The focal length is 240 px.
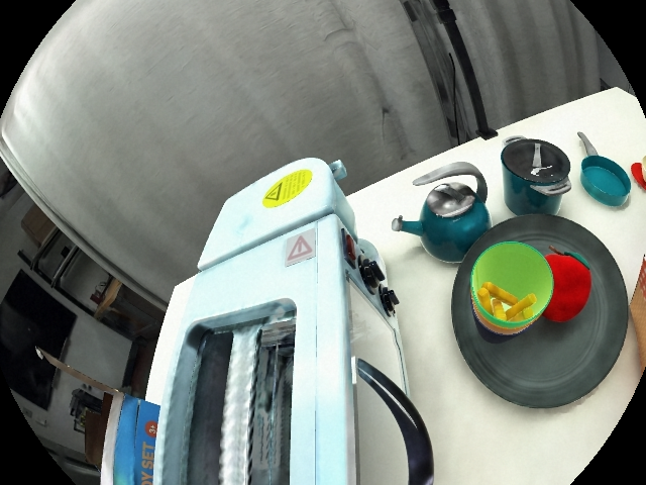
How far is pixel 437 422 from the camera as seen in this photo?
19.5cm

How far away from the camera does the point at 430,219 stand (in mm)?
303

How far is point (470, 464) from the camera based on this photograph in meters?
0.14

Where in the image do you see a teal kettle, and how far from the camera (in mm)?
(441, 238), 295 mm

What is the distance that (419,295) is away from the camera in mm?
314

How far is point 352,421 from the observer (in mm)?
92

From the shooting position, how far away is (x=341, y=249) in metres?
0.17

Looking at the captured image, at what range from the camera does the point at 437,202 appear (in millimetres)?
295

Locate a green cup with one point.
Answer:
(512, 268)

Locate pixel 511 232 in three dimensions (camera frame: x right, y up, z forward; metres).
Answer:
(0.270, 0.014, 0.267)

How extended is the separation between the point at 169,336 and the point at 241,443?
64.7 cm

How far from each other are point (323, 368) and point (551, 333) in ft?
0.91

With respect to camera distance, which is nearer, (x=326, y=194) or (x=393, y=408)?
(x=393, y=408)

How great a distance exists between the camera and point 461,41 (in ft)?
0.98

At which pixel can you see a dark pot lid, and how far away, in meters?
[537, 161], 0.217 meters

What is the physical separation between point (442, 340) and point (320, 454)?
0.24 meters

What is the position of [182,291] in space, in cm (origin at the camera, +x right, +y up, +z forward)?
(-48.4, -16.8, 71.0)

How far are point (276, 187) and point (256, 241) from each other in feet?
0.26

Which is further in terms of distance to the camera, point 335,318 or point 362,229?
point 362,229

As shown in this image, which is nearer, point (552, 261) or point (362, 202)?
point (552, 261)
